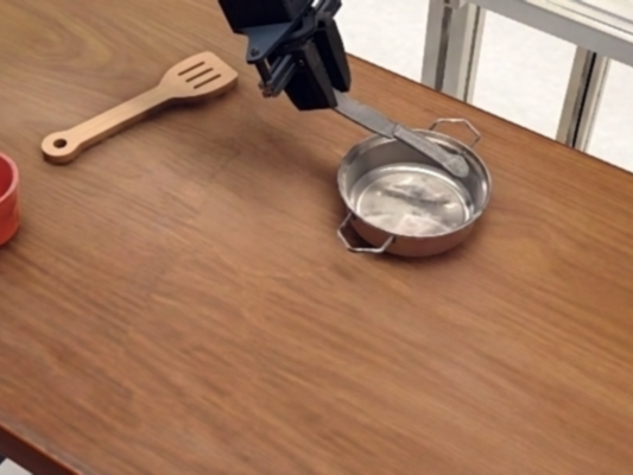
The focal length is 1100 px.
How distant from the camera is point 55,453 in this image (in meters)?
0.606

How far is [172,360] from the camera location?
0.650 meters

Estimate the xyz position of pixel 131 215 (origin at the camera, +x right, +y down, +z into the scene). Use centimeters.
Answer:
(-12.2, -1.4, 72.9)

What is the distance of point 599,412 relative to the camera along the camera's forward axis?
629mm

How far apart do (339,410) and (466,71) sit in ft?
1.432

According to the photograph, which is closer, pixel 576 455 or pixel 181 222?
pixel 576 455

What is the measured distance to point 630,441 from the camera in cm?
61.6

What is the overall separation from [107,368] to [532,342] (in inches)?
9.95

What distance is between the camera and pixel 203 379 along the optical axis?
25.22 inches

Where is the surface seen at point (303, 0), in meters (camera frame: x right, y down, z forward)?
(-0.008, -0.141, 0.657)

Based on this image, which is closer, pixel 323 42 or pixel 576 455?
pixel 576 455

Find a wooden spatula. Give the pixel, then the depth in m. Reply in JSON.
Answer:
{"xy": [176, 86], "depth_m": 0.805}

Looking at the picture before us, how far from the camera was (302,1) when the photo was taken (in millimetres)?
656

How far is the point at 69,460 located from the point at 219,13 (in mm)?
412

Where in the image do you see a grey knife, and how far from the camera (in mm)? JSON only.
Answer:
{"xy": [450, 160], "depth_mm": 696}

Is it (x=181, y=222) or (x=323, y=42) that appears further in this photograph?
(x=181, y=222)

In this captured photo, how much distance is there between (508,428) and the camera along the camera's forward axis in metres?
0.621

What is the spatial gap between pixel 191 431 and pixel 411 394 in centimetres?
12.7

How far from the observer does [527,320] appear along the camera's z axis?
0.674m
